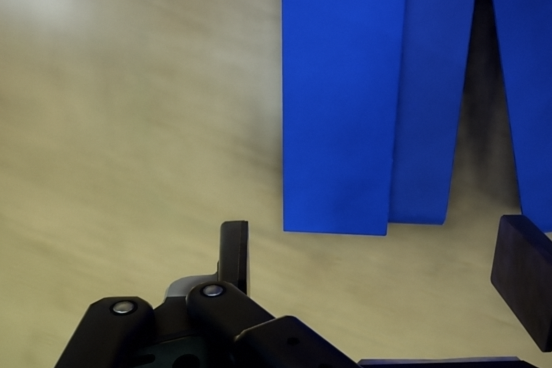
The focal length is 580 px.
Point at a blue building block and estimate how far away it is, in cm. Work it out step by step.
Pixel: (352, 16)
Edge pixels: (282, 97), (462, 97)
Apparent size = 462 - 282 = 180 px
Real size ≈ 5.9 cm
Distance from the camera = focal length · real size / apparent size = 580 · 5.9 / 180 = 19.0 cm
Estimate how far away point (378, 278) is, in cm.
25.5
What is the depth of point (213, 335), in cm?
11.4
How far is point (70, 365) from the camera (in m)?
0.101
